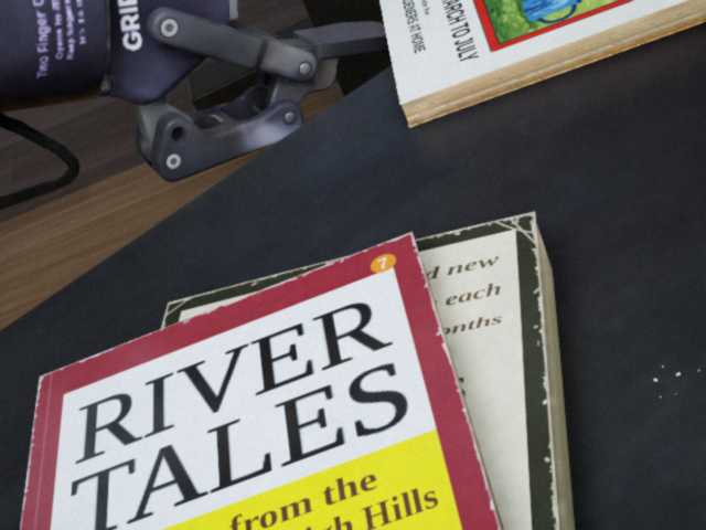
<question>Depth of the spot at pixel (x=487, y=110) from the viewer, in centimetres? Number only.</question>
<answer>37.7</answer>
<question>Can you tell how far the spot at pixel (x=239, y=409) is from the camera, in centimetres? Number only.</question>
<answer>26.2</answer>
<question>At what distance from the camera does the spot at pixel (x=650, y=221) appear, in centimetres? Number only.</question>
<answer>30.8</answer>
<question>Is the spot at pixel (x=680, y=443) nearer the camera than the spot at pixel (x=332, y=223) is? (Y/N)</question>
<answer>Y</answer>
